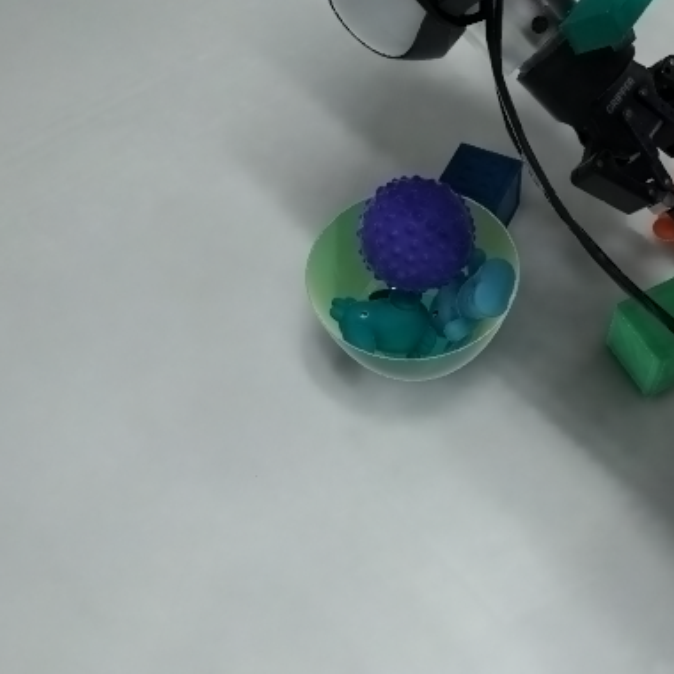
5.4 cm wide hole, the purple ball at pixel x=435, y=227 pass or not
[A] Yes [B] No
[B]

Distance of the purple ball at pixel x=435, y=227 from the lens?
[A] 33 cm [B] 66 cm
[B]

